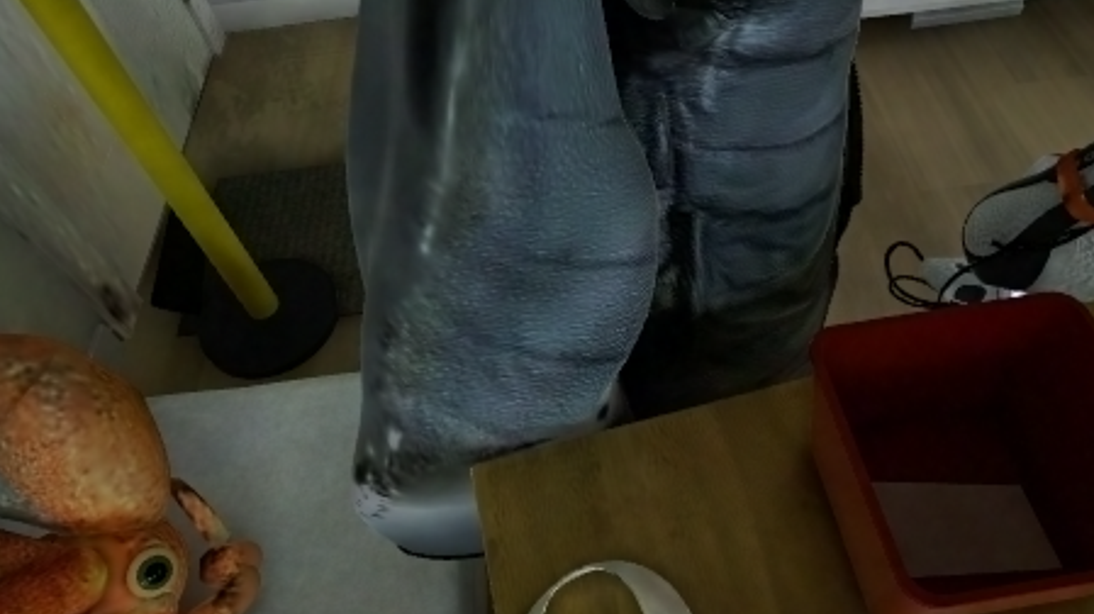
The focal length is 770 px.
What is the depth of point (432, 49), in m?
0.325
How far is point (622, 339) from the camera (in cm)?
40.9
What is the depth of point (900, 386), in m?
0.415
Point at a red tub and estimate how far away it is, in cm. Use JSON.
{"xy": [951, 415], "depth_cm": 44.0}
